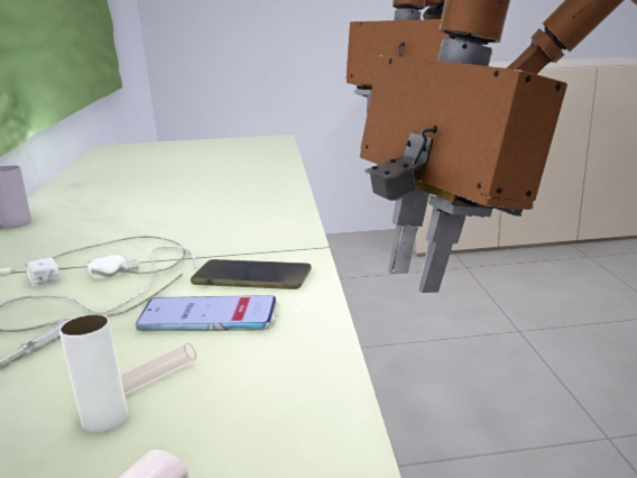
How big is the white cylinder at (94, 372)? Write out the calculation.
Physical size ≈ 10.7 cm
Edge pixels: (81, 315), (108, 429)
Apparent size = √((108 - 81)² + (429 - 315)²) = 117 px
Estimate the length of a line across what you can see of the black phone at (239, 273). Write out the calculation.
Physical size ≈ 16.4 cm
Edge pixels: (196, 272), (307, 276)
Apparent size = √((307 - 196)² + (276 - 272)²) = 111 px
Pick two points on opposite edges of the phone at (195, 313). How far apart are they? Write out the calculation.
Physical size ≈ 16.6 cm
Edge pixels: (141, 313), (273, 313)
Apparent size = 273 - 141 = 132 px
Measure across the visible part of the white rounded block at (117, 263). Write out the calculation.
Physical size ≈ 6.9 cm
Edge pixels: (88, 270), (136, 260)
Apparent size = √((136 - 88)² + (270 - 260)²) = 49 px
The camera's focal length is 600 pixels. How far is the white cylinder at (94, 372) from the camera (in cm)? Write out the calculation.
Depth = focal length · physical size / apparent size = 600 · 10.7 / 117 = 54.9 cm
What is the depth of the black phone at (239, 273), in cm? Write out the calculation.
Depth = focal length · physical size / apparent size = 600 · 16.4 / 111 = 88.6 cm
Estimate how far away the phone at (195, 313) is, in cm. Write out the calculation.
Depth = focal length · physical size / apparent size = 600 · 16.6 / 132 = 75.5 cm
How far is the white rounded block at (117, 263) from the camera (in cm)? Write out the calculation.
Depth = focal length · physical size / apparent size = 600 · 6.9 / 49 = 84.5 cm
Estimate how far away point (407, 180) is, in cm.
41.8
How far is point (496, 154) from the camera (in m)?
0.366
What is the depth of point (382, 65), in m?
0.470
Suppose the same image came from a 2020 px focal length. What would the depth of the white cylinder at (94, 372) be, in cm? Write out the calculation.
Depth = focal length · physical size / apparent size = 2020 · 10.7 / 117 = 184.7 cm
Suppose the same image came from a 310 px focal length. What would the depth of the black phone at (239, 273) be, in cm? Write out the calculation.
Depth = focal length · physical size / apparent size = 310 · 16.4 / 111 = 45.8 cm
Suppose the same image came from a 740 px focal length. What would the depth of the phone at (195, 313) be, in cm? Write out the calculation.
Depth = focal length · physical size / apparent size = 740 · 16.6 / 132 = 93.1 cm
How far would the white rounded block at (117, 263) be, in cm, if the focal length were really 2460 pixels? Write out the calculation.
Depth = focal length · physical size / apparent size = 2460 · 6.9 / 49 = 346.4 cm
